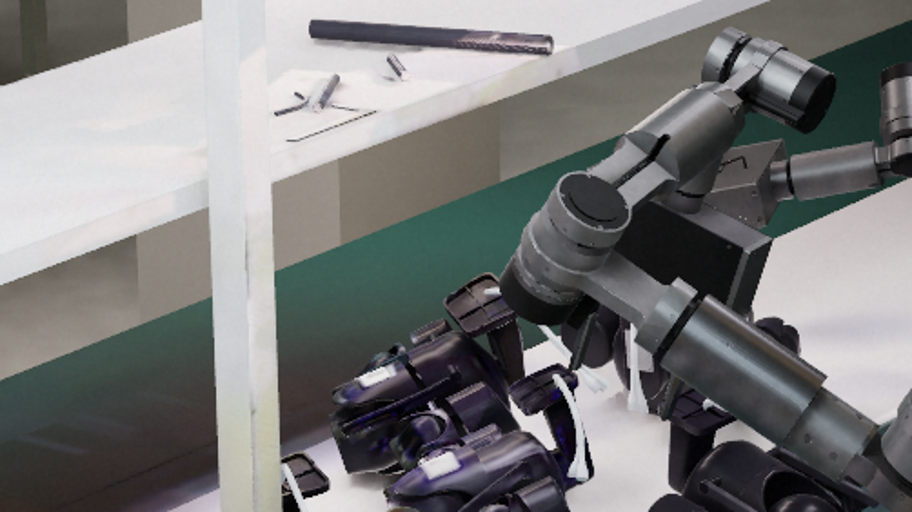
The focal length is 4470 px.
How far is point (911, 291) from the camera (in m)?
4.83
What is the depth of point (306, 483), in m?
3.88
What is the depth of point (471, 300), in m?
4.30
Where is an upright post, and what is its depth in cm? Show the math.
Pixel: (247, 338)
Edges: (216, 369), (277, 367)
Apparent span = √((277 - 216)² + (369 - 367)²) = 61 px
Physical span ≈ 5.0 cm
Depth = focal length · physical span / apparent span = 4470 · 5.0 / 61 = 366.4 cm
